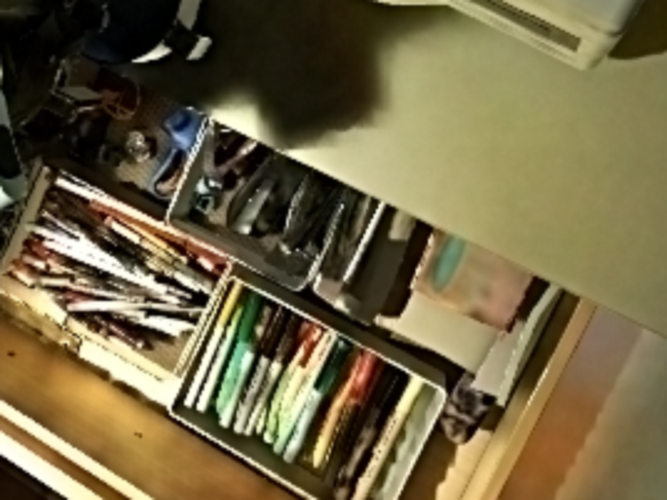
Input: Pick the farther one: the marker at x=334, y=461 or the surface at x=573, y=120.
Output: the marker at x=334, y=461
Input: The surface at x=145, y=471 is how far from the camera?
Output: 842 mm
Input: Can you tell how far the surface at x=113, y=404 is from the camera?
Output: 922 mm
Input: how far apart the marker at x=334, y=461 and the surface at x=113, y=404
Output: 236 mm
